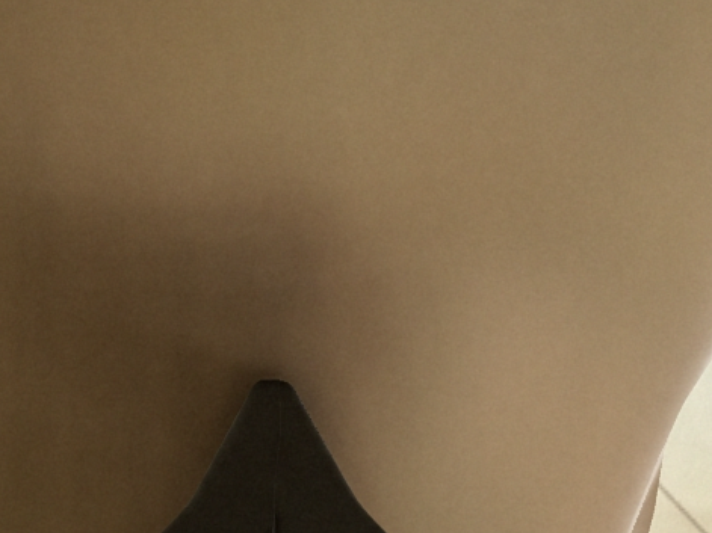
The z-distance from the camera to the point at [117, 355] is four inches.
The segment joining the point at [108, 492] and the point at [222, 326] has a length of one inch.
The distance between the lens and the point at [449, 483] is five inches.
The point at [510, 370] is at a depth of five inches.
